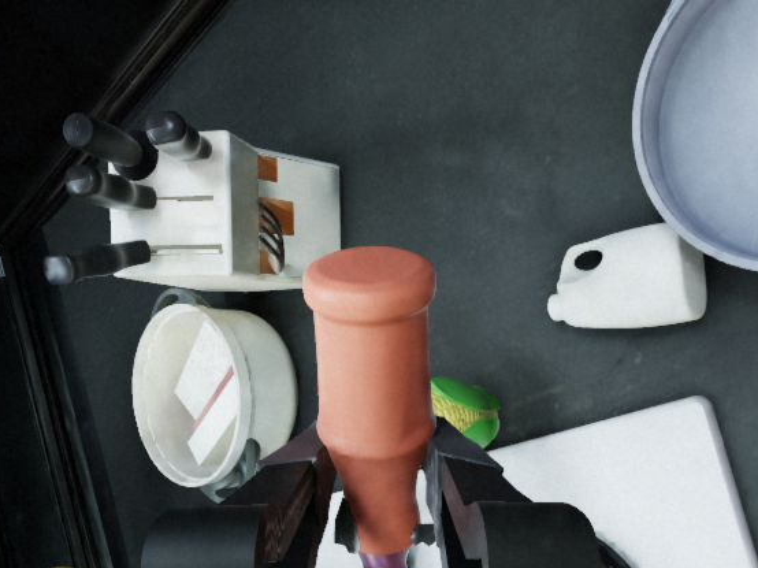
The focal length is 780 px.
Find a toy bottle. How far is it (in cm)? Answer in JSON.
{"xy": [368, 330], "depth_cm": 16.4}
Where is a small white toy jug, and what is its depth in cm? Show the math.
Location: (642, 268)
Edges: (556, 285), (704, 269)
Apparent size = sqrt((704 - 556)^2 + (285 - 269)^2) = 149 px
Physical size ≈ 6.3 cm
Distance = focal length * physical size / apparent size = 780 * 6.3 / 149 = 33.0 cm
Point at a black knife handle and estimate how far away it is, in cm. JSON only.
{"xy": [116, 253], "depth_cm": 35.7}
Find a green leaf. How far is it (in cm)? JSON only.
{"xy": [459, 389], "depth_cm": 38.0}
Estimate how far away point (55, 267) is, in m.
0.332
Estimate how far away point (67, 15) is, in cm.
52.0
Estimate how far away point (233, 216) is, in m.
0.388
